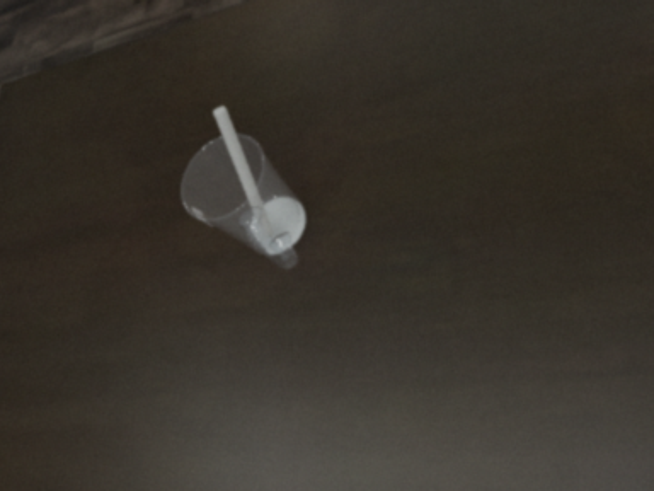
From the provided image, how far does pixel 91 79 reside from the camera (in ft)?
2.965

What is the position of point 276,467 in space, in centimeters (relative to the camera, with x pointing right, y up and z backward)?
(-4.1, -18.3, -57.7)

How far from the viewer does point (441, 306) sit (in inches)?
22.61

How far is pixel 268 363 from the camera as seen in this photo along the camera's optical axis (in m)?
0.620

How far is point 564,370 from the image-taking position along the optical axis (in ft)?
1.692

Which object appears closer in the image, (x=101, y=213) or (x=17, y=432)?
(x=17, y=432)

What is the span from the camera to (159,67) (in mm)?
853

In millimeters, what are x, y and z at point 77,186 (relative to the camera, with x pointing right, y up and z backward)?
(-299, 71, -829)

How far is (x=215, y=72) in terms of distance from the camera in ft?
2.640

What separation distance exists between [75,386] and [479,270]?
0.419 m

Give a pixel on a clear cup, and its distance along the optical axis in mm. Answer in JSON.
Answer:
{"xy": [273, 212], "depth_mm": 606}

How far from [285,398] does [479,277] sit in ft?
0.628

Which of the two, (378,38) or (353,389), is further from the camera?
(378,38)

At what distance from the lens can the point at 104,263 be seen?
29.82 inches

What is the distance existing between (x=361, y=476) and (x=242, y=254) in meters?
0.243

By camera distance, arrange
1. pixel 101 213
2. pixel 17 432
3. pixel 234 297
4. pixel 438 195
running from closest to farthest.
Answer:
pixel 438 195 < pixel 234 297 < pixel 17 432 < pixel 101 213

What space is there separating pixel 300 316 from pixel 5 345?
14.60 inches

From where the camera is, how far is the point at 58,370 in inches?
28.46

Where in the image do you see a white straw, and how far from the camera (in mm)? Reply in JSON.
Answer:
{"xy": [232, 144], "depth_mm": 597}
